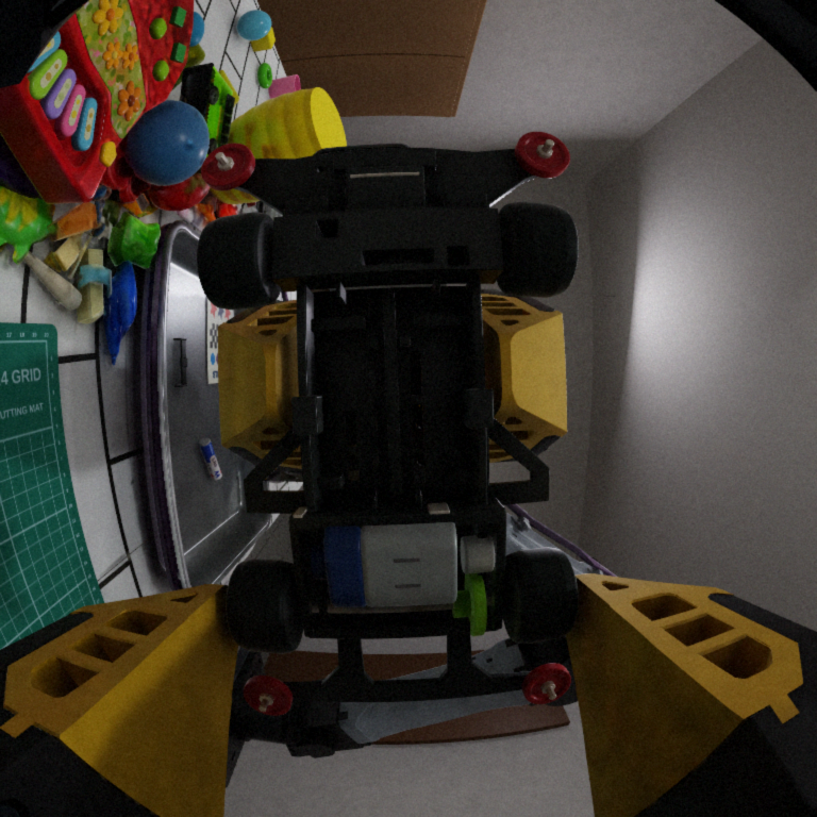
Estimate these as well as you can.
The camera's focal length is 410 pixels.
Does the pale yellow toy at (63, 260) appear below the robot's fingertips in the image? no
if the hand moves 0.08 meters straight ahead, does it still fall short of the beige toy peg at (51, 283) yes
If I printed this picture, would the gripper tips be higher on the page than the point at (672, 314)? no
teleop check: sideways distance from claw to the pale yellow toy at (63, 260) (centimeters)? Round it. left: 19
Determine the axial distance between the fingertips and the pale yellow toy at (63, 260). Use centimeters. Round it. 12
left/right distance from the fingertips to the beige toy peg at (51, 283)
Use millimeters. left: 196
